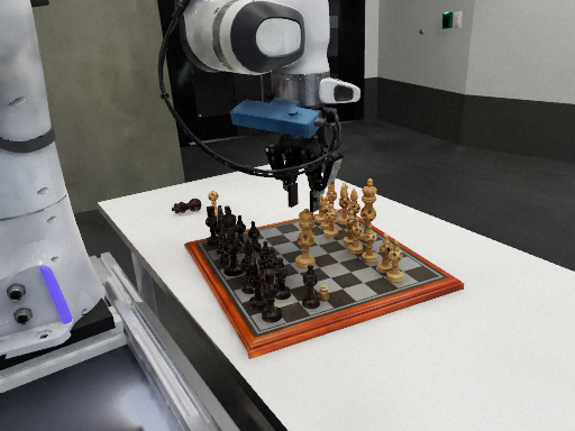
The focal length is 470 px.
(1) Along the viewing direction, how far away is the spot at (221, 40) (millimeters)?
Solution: 605 mm
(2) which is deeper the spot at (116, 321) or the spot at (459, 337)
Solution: the spot at (459, 337)
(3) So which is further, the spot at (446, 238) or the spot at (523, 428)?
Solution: the spot at (446, 238)
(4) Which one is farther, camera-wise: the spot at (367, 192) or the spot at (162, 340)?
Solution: the spot at (367, 192)
